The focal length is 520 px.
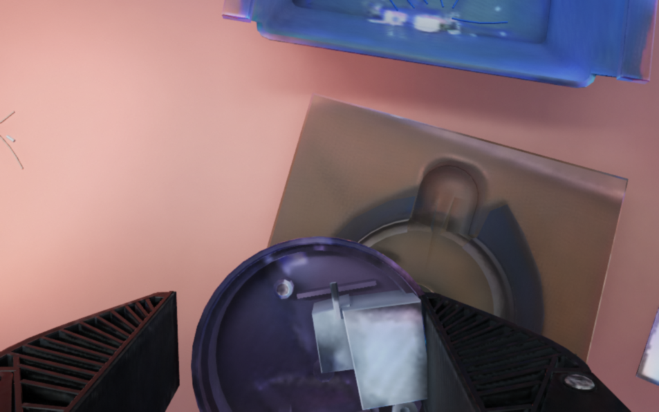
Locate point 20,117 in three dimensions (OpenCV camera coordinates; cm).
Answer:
(-12.9, -3.7, 21.7)

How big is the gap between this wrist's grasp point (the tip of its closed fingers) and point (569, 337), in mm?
88

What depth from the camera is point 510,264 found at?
0.176 metres

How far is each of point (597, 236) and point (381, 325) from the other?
9.8cm

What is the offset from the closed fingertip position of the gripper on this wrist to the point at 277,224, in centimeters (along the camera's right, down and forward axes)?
(-1.5, -2.7, 3.5)

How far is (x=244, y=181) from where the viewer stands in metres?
0.214

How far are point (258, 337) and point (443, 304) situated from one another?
0.167ft

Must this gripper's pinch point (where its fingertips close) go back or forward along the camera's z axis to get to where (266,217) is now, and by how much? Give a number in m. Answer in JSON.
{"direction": "forward", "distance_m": 0.070}

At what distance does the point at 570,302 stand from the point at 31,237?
206mm

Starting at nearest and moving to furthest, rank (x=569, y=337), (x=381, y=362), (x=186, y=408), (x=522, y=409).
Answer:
(x=522, y=409) → (x=381, y=362) → (x=569, y=337) → (x=186, y=408)

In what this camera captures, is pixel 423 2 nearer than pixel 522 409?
No

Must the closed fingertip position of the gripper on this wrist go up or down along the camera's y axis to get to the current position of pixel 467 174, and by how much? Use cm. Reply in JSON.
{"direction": "up", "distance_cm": 4.4}

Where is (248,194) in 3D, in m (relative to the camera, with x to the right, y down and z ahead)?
(-0.033, -0.005, 0.214)

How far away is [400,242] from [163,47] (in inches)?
5.08

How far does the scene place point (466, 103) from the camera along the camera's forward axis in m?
0.218

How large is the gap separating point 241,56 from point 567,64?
128 millimetres

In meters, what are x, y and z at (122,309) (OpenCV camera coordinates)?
(-0.049, 0.025, 0.123)

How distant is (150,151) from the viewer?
216 mm

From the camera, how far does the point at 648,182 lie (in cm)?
21.4

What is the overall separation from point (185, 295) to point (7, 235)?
77 mm

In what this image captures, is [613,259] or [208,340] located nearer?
[208,340]

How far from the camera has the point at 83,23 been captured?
8.73 inches

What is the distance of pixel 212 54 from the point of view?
220mm

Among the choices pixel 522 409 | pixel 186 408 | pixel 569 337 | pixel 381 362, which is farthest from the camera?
pixel 186 408

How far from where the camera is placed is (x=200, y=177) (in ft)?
0.704

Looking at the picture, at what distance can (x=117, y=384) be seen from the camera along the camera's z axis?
9.7 cm

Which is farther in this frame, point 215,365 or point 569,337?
point 569,337
